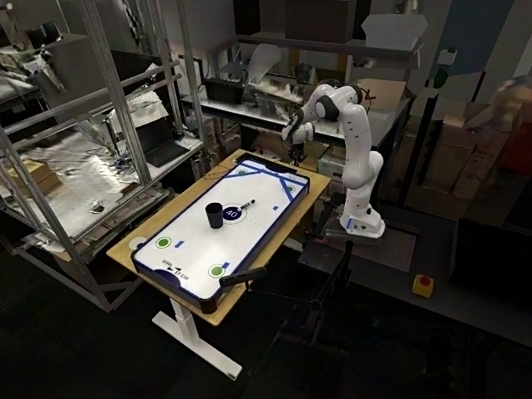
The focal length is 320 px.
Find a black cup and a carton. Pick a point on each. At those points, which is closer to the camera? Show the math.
Black cup: at (215, 212), depth: about 168.6 cm
Carton: at (53, 178), depth: about 217.7 cm
Compare the depths: 168.6 < 217.7
Answer: black cup
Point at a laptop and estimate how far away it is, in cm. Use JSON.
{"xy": [169, 149], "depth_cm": 248.2}
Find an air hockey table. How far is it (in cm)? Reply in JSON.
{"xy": [199, 257], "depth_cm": 152.2}
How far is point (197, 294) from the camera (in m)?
1.37
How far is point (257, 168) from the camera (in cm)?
208.5
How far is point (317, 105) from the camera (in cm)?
136.0
